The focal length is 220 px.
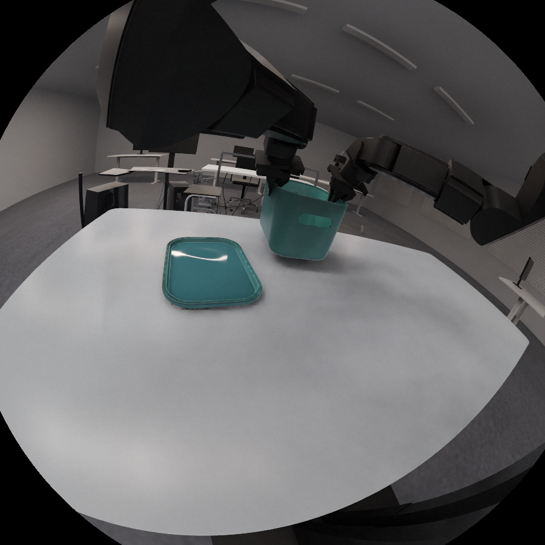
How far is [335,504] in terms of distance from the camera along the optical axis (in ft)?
0.36

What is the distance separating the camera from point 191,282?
36.4 centimetres

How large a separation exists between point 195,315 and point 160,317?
53 millimetres

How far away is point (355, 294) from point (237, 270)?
258 mm

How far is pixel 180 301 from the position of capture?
30.6 centimetres

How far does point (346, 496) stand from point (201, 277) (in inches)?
15.36

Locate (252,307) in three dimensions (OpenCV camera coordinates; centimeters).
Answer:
(-3.3, 5.6, 34.6)

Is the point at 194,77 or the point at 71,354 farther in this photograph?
the point at 71,354

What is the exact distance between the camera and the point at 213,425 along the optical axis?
0.561 feet

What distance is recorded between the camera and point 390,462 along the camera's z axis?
0.478ft

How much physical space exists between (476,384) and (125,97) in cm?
60.2

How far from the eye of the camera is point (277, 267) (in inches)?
18.94

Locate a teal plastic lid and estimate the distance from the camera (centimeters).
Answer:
[211, 260], 44.5 centimeters

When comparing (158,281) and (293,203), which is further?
(293,203)

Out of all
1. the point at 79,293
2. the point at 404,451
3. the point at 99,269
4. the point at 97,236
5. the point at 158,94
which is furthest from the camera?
the point at 97,236

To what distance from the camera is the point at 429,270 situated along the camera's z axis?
0.75 meters

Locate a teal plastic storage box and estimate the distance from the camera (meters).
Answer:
(300, 226), 0.433 meters

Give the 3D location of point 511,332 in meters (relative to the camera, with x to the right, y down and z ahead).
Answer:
(0.941, 0.234, 0.445)

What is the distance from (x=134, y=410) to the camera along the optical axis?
15.7 centimetres
